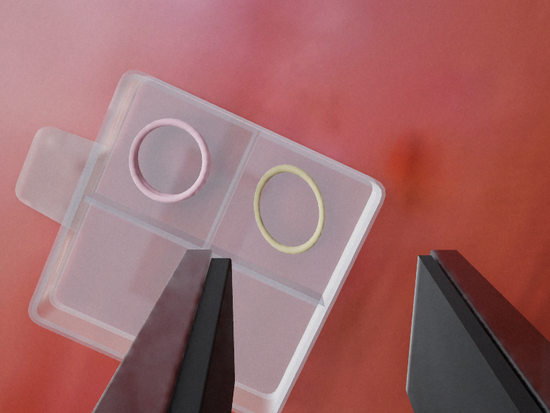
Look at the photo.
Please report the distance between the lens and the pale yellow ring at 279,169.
About 13.1 cm
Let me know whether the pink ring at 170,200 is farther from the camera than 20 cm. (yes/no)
No
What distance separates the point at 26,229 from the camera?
About 14.0 cm
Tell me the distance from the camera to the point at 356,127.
About 13.4 cm
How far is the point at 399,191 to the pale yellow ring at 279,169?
About 3.2 cm
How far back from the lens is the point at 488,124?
About 13.3 cm
